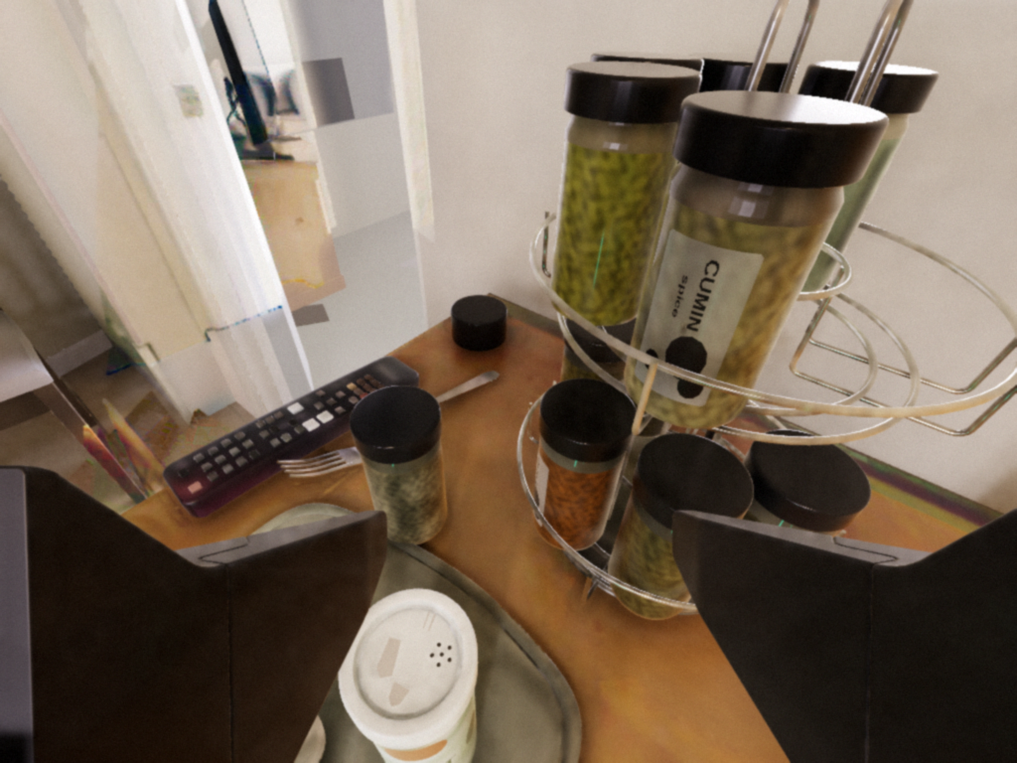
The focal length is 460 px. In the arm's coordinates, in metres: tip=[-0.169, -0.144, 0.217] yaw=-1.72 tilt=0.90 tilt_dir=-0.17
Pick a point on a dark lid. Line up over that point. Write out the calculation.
Dark lid: pixel (485, 315)
Spot straight below the gripper: (507, 728)
Error right in the picture: about -0.022 m
Error up in the picture: about 0.296 m
Picture right, in the arm's axes = (cos(yaw), sin(yaw)) = (cos(-1.72), sin(-1.72)) = (-0.149, -0.989)
Picture up, in the arm's axes = (-sin(yaw), cos(yaw)) = (0.989, -0.149)
Move = error right * picture right + error up * picture up = -0.022 * (-0.149, -0.989) + 0.296 * (0.989, -0.149) = (0.296, -0.022) m
Target = tip + move = (-0.169, -0.144) + (0.296, -0.022) = (0.127, -0.166) m
Length of the move = sqrt(0.296^2 + (-0.022)^2) = 0.297 m
Lined up to begin with (within 0.02 m)? 0.297 >= 0.02, so no
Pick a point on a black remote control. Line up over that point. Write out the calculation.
Black remote control: pixel (218, 463)
Spot straight below the gripper: (507, 728)
Error right in the picture: about -0.180 m
Error up in the picture: about 0.129 m
Picture right, in the arm's axes = (cos(yaw), sin(yaw)) = (cos(-1.72), sin(-1.72)) = (-0.149, -0.989)
Picture up, in the arm's axes = (-sin(yaw), cos(yaw)) = (0.989, -0.149)
Move = error right * picture right + error up * picture up = -0.180 * (-0.149, -0.989) + 0.129 * (0.989, -0.149) = (0.154, 0.159) m
Target = tip + move = (-0.169, -0.144) + (0.154, 0.159) = (-0.015, 0.015) m
Length of the move = sqrt(0.154^2 + 0.159^2) = 0.221 m
Lined up to begin with (within 0.02 m)? 0.221 >= 0.02, so no
